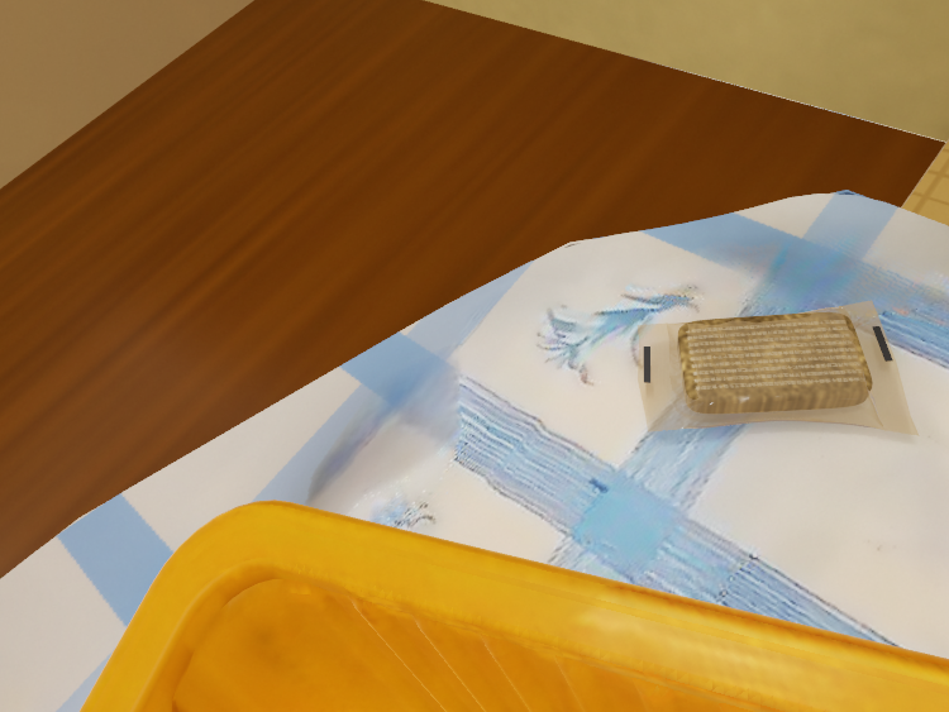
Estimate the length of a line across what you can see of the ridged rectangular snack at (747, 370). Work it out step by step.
Physical size ≈ 8.5 cm
Opposite edges: (637, 373), (898, 367)
Apparent size = √((898 − 637)² + (373 − 367)²) = 261 px
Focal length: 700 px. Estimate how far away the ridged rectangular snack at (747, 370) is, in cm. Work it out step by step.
Depth = focal length × physical size ÷ apparent size = 700 × 8.5 ÷ 261 = 22.8 cm
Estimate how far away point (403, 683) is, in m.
0.152
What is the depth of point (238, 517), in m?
0.143
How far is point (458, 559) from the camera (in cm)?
12.6
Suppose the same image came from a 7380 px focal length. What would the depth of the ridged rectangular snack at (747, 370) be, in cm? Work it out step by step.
Depth = focal length × physical size ÷ apparent size = 7380 × 8.5 ÷ 261 = 240.3 cm
